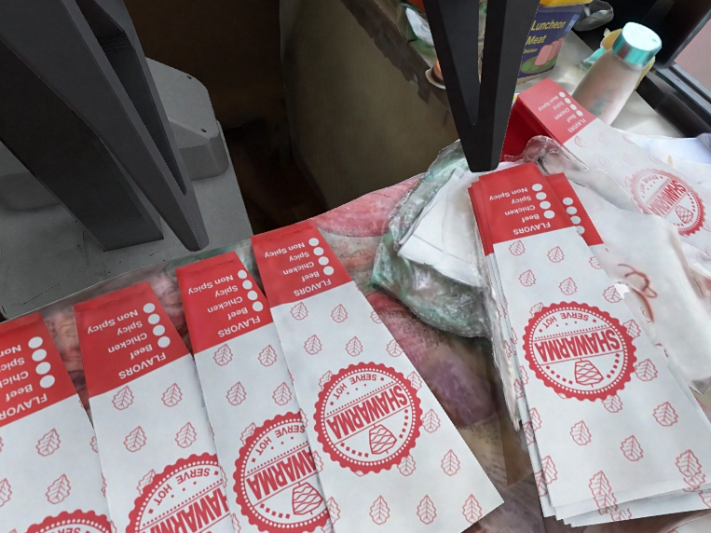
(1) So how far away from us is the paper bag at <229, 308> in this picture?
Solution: Approximately 298 mm
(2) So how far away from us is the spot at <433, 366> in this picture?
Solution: Approximately 292 mm
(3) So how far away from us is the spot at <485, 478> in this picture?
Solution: Approximately 247 mm
